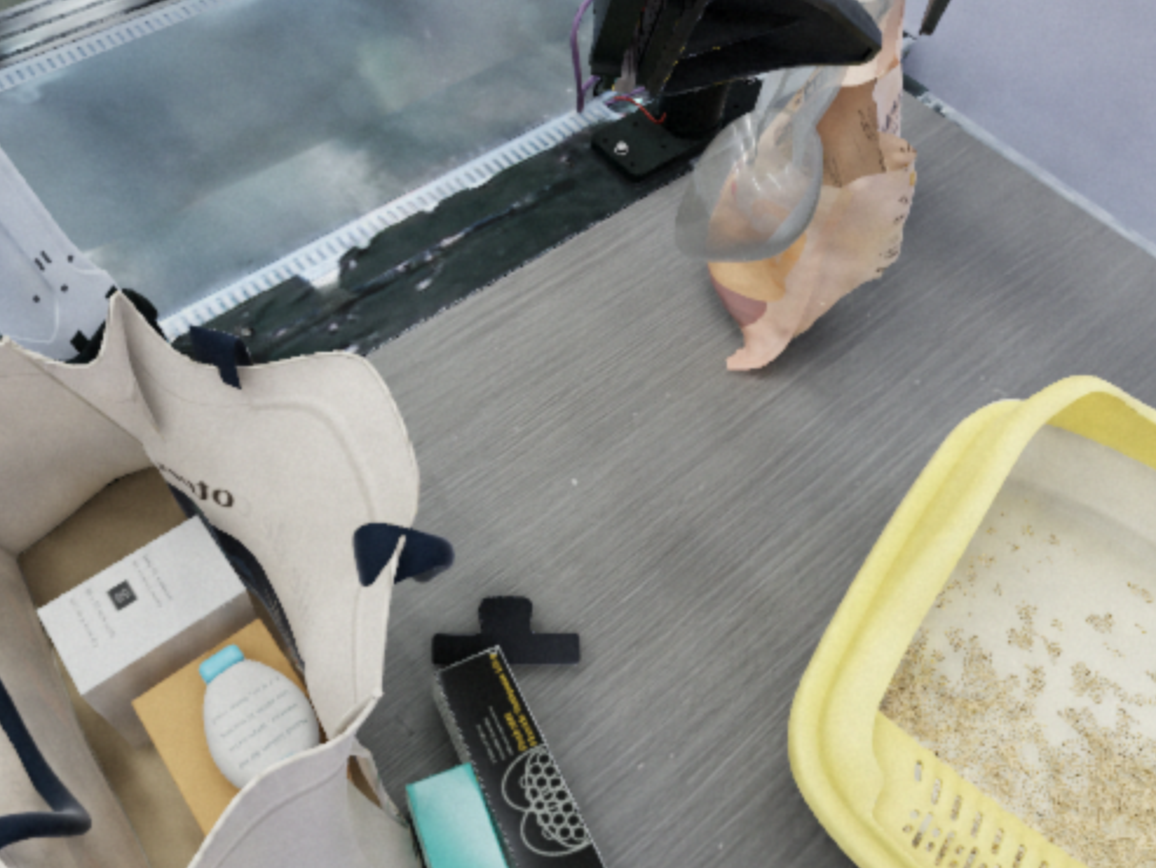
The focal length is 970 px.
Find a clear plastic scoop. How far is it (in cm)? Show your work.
Location: (772, 186)
Opposite edges: (706, 149), (822, 174)
Size in the image = √((822 − 706)² + (174 − 149)²) = 119 px
Real size ≈ 5.2 cm
Distance = focal length × real size / size in the image = 970 × 5.2 / 119 = 42.4 cm
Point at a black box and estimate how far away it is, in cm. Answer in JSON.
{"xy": [524, 789], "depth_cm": 56.7}
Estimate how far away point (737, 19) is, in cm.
32.1
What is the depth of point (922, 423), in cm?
77.8
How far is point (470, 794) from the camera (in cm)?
56.4
